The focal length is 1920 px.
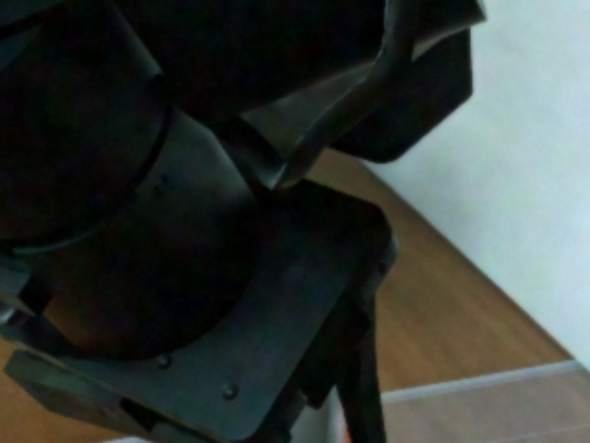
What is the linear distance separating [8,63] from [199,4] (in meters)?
0.037

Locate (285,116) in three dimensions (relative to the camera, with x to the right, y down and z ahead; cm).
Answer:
(-0.2, -2.5, 45.8)

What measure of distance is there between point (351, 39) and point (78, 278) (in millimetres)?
87

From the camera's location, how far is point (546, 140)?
1.155 metres

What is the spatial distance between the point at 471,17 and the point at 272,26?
0.039m

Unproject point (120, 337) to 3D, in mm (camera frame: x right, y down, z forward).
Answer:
(-40, 26, 435)

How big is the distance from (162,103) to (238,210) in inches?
1.71

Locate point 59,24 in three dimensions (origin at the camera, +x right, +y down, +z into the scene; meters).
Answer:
(-0.045, -0.037, 0.366)

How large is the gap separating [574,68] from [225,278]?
27.43 inches

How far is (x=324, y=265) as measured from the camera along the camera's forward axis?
17.37 inches

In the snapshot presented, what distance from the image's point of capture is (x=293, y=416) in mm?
436

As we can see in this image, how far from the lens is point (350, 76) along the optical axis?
1.506 feet

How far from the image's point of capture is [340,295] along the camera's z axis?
43.6cm

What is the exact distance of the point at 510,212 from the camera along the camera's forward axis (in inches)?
48.30

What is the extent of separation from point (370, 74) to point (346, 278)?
0.093 meters

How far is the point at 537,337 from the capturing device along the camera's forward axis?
3.910 ft

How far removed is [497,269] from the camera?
1.262 metres

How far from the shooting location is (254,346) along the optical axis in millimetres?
436
